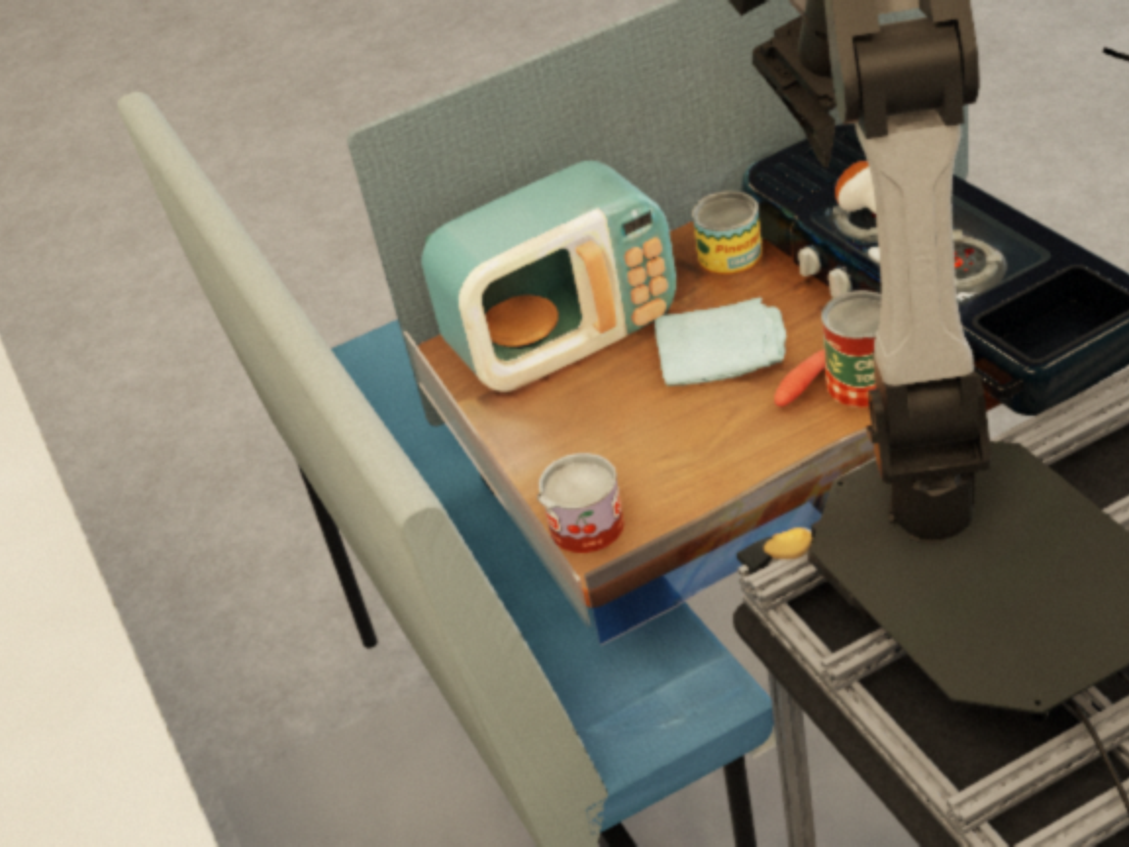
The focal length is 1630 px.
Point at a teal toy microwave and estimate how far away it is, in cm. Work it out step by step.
Position in the image: (516, 318)
Opposite edges: (439, 328), (664, 215)
Apparent span = sqrt((664 - 439)**2 + (328 - 215)**2) = 252 px
Real span ~ 24.2 cm
Depth = focal length * real span / apparent span = 1630 * 24.2 / 252 = 156.5 cm
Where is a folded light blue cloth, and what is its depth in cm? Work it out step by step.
Position in the image: (704, 346)
Opposite edges: (658, 354), (785, 330)
Apparent span = sqrt((785 - 658)**2 + (354 - 330)**2) = 129 px
Real span ~ 12.5 cm
Depth = focal length * real span / apparent span = 1630 * 12.5 / 129 = 157.9 cm
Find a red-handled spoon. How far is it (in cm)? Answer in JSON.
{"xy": [790, 387], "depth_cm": 149.6}
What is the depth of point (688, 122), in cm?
168.3
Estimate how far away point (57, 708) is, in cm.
133.8
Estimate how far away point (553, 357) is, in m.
1.582
